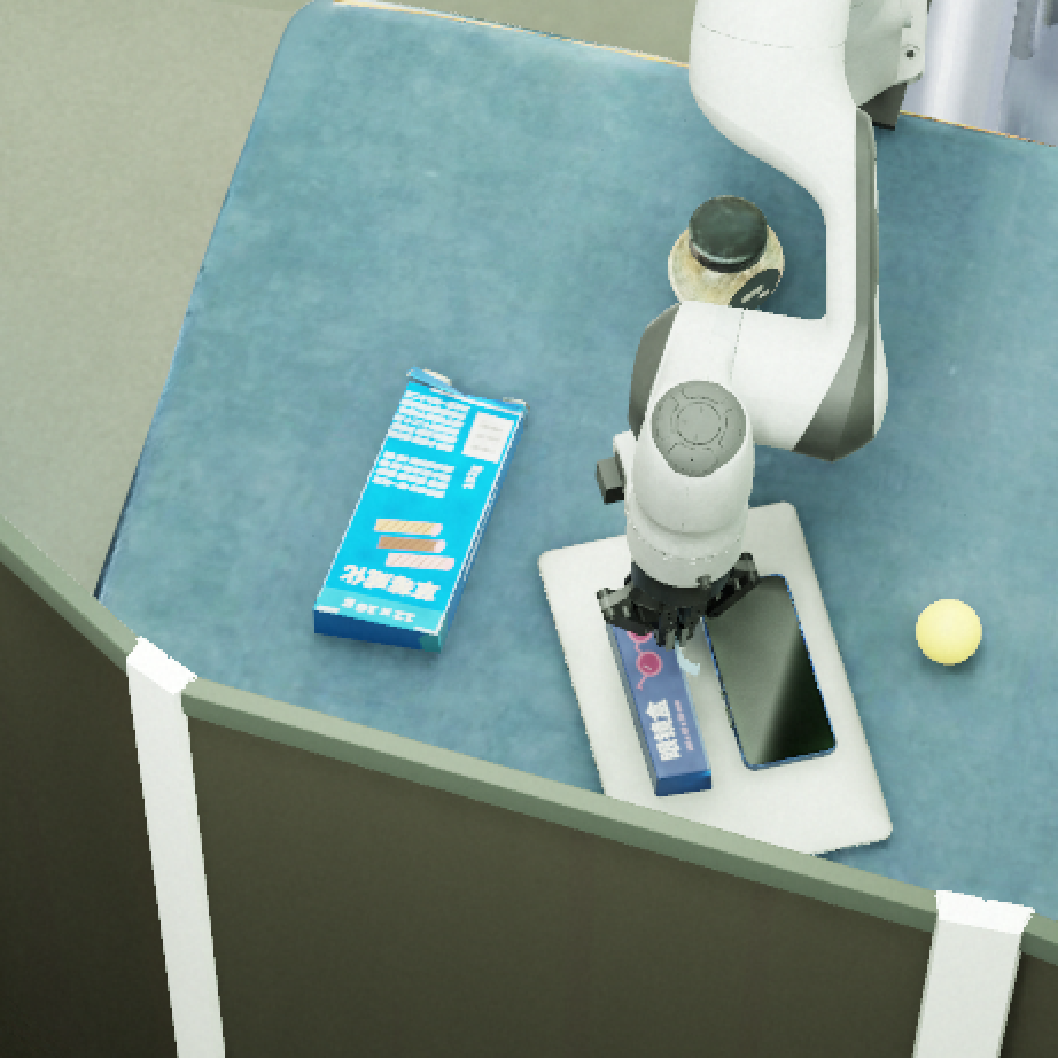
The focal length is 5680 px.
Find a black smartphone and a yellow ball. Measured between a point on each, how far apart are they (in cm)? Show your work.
Black smartphone: pixel (774, 724), depth ~ 443.9 cm
Yellow ball: pixel (948, 634), depth ~ 444.4 cm
Offset in the image plane ~ 15.4 cm
Depth offset = 444.4 - 443.9 = 0.5 cm
Distance = sqrt(offset in the image plane**2 + depth offset**2) = sqrt(15.4**2 + 0.5**2) = 15.4 cm
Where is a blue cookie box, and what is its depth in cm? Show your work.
Pixel: (409, 489)
Opposite edges: (372, 642), (464, 394)
Size in pixels = sqrt((464 - 372)**2 + (642 - 394)**2) = 265 px
Physical size ~ 22.0 cm
Distance = focal length * physical size / size in pixels = 5680 * 22.0 / 265 = 471.5 cm
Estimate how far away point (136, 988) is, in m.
3.932
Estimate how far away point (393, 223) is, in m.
4.686
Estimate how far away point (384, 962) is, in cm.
362.8
